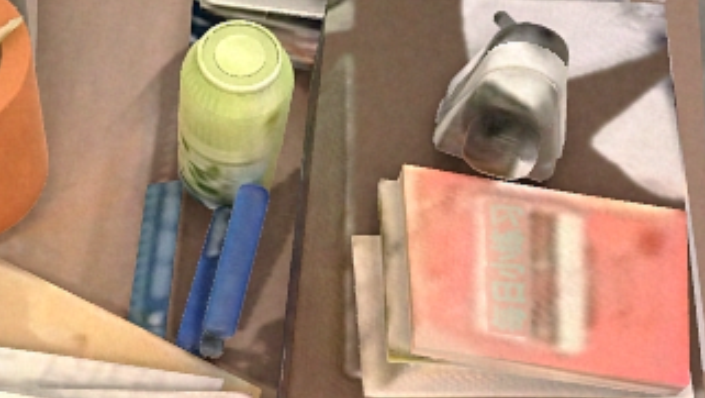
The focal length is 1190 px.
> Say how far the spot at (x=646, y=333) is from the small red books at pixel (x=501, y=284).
Close to 0.088 m.
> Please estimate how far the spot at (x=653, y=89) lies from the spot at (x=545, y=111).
About 0.157 m.
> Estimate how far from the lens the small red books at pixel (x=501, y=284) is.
Close to 0.756 m.
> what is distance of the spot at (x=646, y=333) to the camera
It's roughly 0.753 m from the lens.
